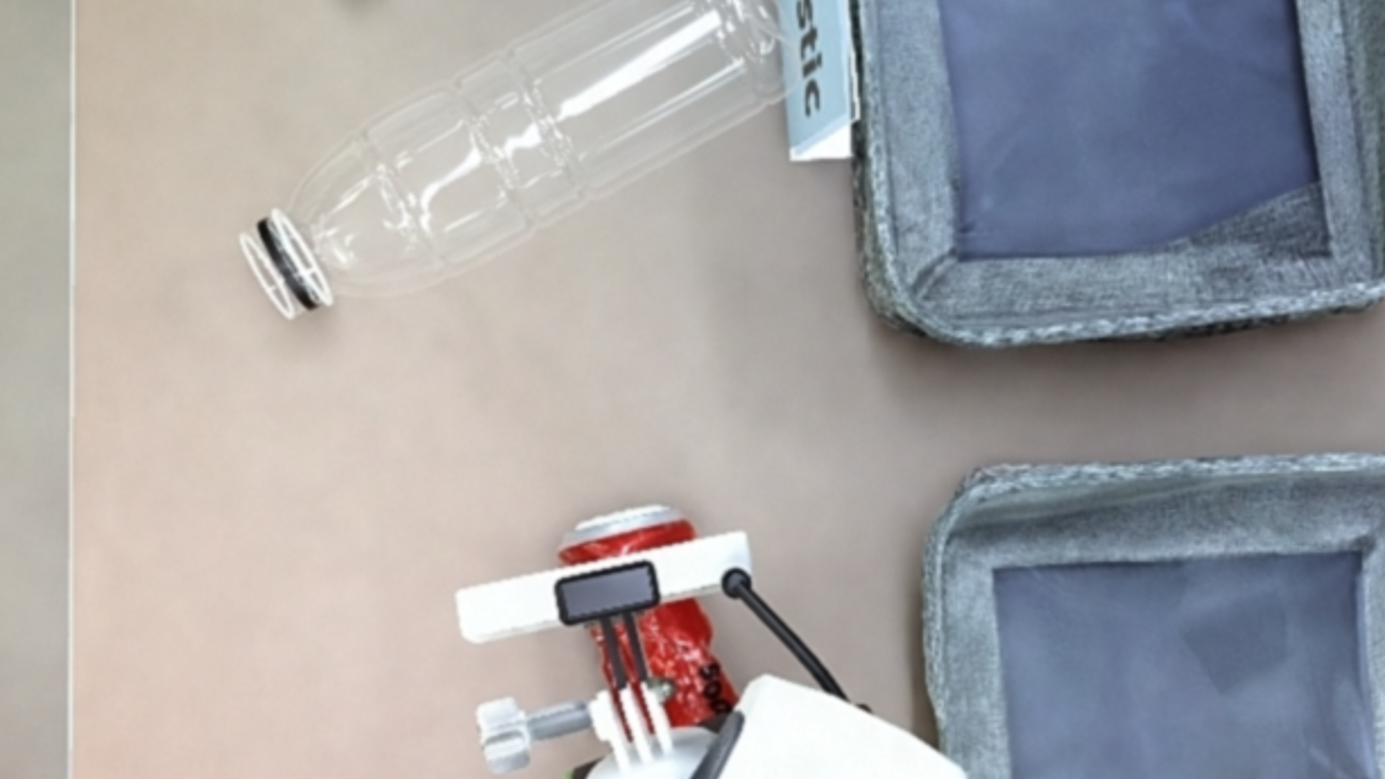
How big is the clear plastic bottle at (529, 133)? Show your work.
Physical size ≈ 23.1 cm
Endpoints: (258, 279), (778, 1)
Size in the image = √((778 − 258)² + (279 − 1)²) = 590 px
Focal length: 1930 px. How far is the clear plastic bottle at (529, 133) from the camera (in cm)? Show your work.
Distance from the camera = focal length × physical size ÷ size in the image = 1930 × 23.1 ÷ 590 = 75.6 cm
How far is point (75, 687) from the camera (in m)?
0.78
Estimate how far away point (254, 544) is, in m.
0.79
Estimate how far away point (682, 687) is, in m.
0.76
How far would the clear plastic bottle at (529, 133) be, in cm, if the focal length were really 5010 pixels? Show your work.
Distance from the camera = focal length × physical size ÷ size in the image = 5010 × 23.1 ÷ 590 = 196.2 cm
